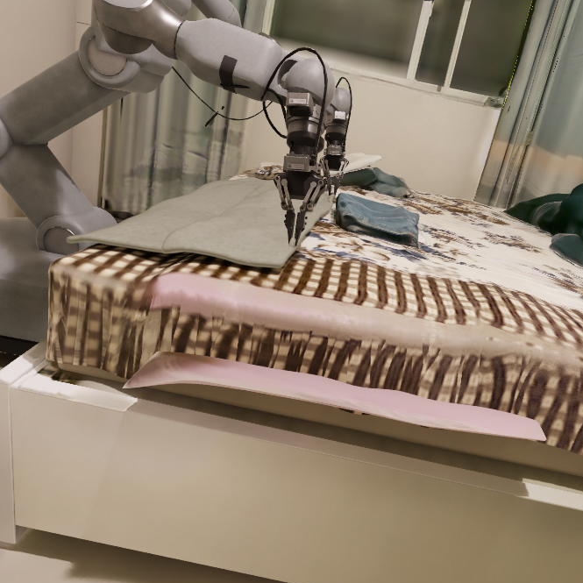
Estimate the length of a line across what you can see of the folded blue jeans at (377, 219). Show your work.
Actual span ≈ 22.0 cm
Edge pixels: (335, 209), (419, 230)
Span in pixels = √((419 − 335)² + (230 − 209)²) = 87 px
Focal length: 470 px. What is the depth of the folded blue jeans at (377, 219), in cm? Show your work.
Distance from the camera = focal length × actual span ÷ span in pixels = 470 × 22.0 ÷ 87 = 118.9 cm
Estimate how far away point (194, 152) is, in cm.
240.1
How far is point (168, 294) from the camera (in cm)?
66.8
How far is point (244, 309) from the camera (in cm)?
65.7
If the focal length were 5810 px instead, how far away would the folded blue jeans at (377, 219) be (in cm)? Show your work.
Distance from the camera = focal length × actual span ÷ span in pixels = 5810 × 22.0 ÷ 87 = 1469.2 cm
